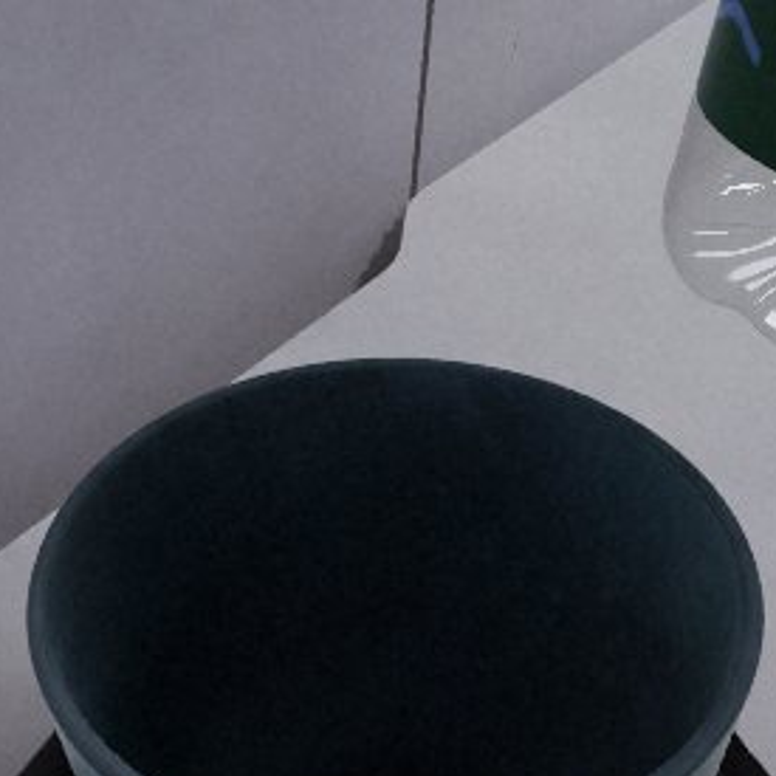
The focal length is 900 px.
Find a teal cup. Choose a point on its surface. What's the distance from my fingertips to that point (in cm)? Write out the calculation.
Where the fingertips would meet: pixel (393, 744), depth ≈ 12.2 cm
Teal cup: pixel (390, 534), depth ≈ 13.6 cm
Ahead = object depth − fingertip depth = 13.6 − 12.2 = 1.4 cm
Right of the fingertips ≈ 0.0 cm
Down from the fingertips ≈ -2.7 cm
Distance = √(ahead² + right² + down²) = √(1.4² + 0.0² + (-2.7)²) = 3.0 cm
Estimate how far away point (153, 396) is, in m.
0.323
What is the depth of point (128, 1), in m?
0.237
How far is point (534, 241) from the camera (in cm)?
38.6
